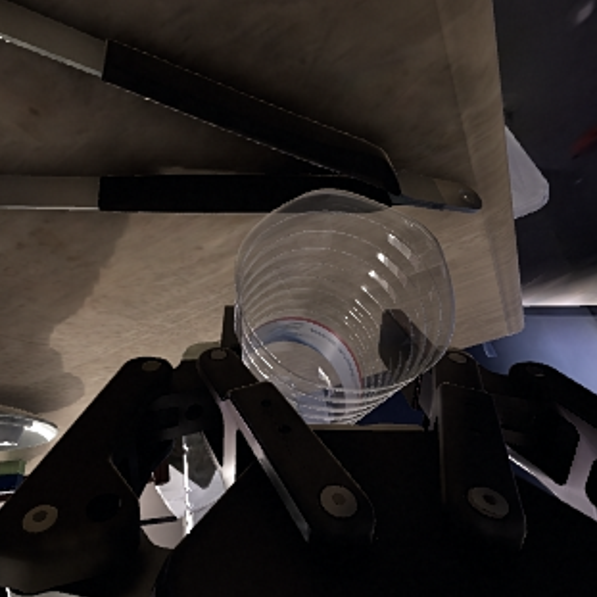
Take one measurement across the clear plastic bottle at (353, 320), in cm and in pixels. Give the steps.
Physical size: about 5.8 cm
Endpoints: (274, 211), (403, 387)
Apparent size = sqrt((403 - 274)^2 + (387 - 211)^2) = 218 px
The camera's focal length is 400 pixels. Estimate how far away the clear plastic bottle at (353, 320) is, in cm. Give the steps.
Distance = focal length * physical size / apparent size = 400 * 5.8 / 218 = 10.6 cm
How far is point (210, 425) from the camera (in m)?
0.115
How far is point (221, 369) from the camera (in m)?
0.109
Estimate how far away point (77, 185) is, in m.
0.159
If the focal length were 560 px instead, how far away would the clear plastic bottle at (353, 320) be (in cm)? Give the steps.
Distance = focal length * physical size / apparent size = 560 * 5.8 / 218 = 14.9 cm
